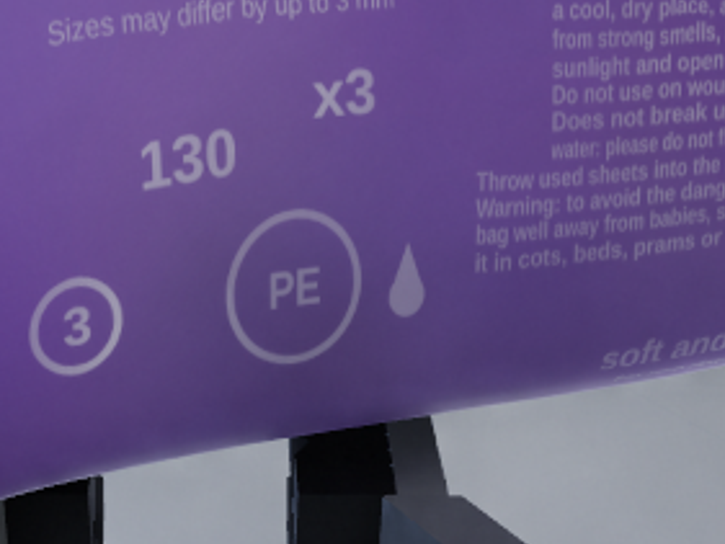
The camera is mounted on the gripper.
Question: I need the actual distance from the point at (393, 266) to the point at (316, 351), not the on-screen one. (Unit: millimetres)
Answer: 10 millimetres or so.

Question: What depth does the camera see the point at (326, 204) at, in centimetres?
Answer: I'd say 13.5 centimetres.

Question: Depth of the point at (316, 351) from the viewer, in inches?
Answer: Depth: 5.5 inches.

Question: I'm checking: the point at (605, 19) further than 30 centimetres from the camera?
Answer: No.

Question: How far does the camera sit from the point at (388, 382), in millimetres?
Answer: Somewhere near 146 millimetres.

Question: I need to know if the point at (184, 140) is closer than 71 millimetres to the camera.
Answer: No.

